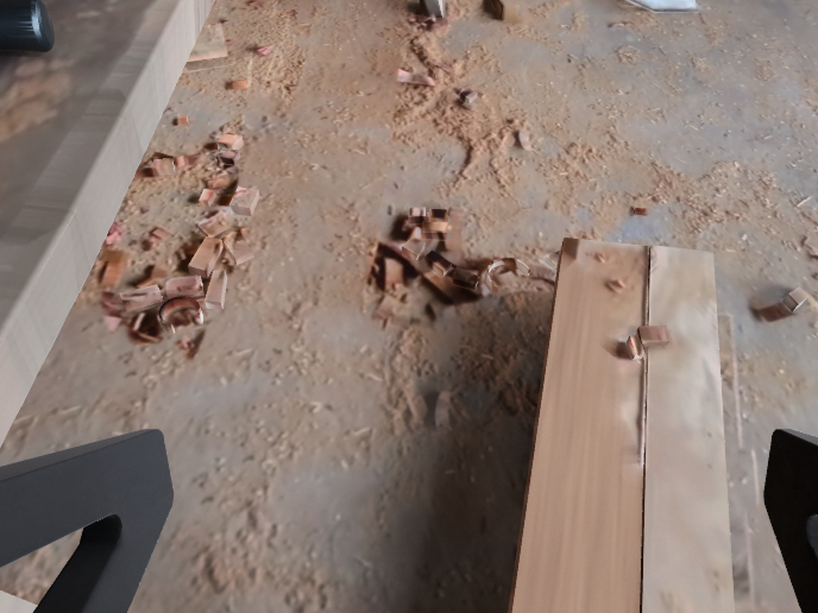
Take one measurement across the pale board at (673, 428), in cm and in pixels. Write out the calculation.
Actual size ≈ 7.7 cm
Endpoints: (644, 428), (723, 428)
Apparent size = 723 − 644 = 79 px
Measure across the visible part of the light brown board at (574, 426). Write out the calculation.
Actual size ≈ 10.1 cm
Endpoints: (535, 425), (644, 430)
Apparent size = √((644 − 535)² + (430 − 425)²) = 109 px
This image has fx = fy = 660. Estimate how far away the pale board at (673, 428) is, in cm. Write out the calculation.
Depth = focal length × actual size ÷ apparent size = 660 × 7.7 ÷ 79 = 64.3 cm
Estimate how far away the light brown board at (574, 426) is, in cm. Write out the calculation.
Depth = focal length × actual size ÷ apparent size = 660 × 10.1 ÷ 109 = 61.2 cm
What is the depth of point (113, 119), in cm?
31.0
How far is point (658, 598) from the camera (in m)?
0.515
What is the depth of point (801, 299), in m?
0.870
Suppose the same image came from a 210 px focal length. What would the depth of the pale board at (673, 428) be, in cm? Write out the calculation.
Depth = focal length × actual size ÷ apparent size = 210 × 7.7 ÷ 79 = 20.5 cm
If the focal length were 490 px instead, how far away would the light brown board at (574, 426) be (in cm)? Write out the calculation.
Depth = focal length × actual size ÷ apparent size = 490 × 10.1 ÷ 109 = 45.4 cm
